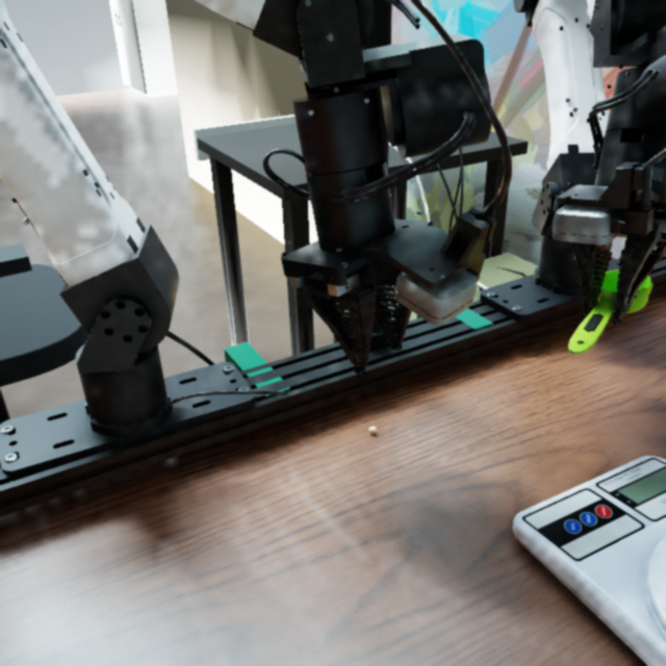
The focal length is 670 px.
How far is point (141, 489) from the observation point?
1.758 feet

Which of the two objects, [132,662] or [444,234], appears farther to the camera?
[444,234]

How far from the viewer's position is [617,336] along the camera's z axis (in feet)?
2.39

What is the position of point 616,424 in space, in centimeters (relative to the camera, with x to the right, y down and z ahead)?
(25.2, 8.1, 59.4)

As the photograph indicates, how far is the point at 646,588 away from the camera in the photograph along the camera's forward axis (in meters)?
0.41

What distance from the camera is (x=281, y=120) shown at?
1716 millimetres

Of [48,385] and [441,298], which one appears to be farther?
[48,385]

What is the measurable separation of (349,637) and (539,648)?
0.379 feet

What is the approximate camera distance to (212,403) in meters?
0.56

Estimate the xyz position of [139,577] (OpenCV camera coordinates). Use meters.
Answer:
(-0.133, 0.168, 0.459)

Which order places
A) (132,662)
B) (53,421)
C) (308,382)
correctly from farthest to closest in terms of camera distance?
(308,382), (53,421), (132,662)

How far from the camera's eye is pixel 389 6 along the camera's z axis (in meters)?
0.52

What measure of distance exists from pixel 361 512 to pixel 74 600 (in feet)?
0.68

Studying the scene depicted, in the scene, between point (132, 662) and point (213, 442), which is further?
point (213, 442)

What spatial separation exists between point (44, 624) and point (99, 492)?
0.12m

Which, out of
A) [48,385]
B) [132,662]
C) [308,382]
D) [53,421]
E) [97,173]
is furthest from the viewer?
[48,385]

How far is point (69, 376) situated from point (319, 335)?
80.6cm

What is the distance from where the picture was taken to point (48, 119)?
1.379ft

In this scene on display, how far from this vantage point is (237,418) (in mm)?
560

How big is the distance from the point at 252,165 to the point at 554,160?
817 millimetres

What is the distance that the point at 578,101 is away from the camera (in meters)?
0.68

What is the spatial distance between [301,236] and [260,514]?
89.2 cm

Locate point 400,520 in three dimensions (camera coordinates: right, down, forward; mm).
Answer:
(50, 140, 498)
